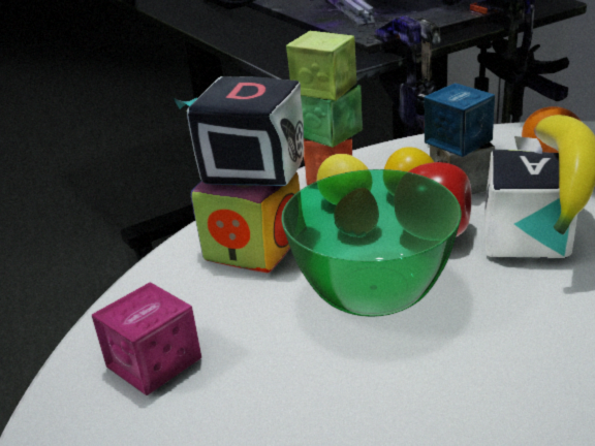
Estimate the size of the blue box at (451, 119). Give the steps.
Real span ≈ 7.4 cm
Endpoints: (424, 119), (493, 119)
Span in the image = 493 − 424 = 69 px
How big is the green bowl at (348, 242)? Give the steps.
Real span ≈ 14.5 cm
Endpoints: (298, 265), (461, 211)
Span in the image = √((461 − 298)² + (265 − 211)²) = 172 px
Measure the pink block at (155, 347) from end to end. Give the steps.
Real span ≈ 7.4 cm
Endpoints: (126, 295), (172, 378)
Span in the image = √((172 − 126)² + (378 − 295)²) = 95 px
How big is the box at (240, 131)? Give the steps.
Real span ≈ 10.7 cm
Endpoints: (190, 131), (303, 131)
Span in the image = 303 − 190 = 113 px
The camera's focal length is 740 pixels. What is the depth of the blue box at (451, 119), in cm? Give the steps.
Distance from the camera = focal length × real span ÷ span in the image = 740 × 7.4 ÷ 69 = 79.4 cm
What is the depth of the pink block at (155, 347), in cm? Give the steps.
Distance from the camera = focal length × real span ÷ span in the image = 740 × 7.4 ÷ 95 = 57.6 cm
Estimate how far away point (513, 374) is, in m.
0.575
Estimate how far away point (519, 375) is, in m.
0.574
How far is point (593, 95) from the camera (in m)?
2.060
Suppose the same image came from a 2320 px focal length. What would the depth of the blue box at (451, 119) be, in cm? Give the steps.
Distance from the camera = focal length × real span ÷ span in the image = 2320 × 7.4 ÷ 69 = 248.8 cm
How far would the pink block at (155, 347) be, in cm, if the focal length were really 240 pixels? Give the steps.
Distance from the camera = focal length × real span ÷ span in the image = 240 × 7.4 ÷ 95 = 18.7 cm
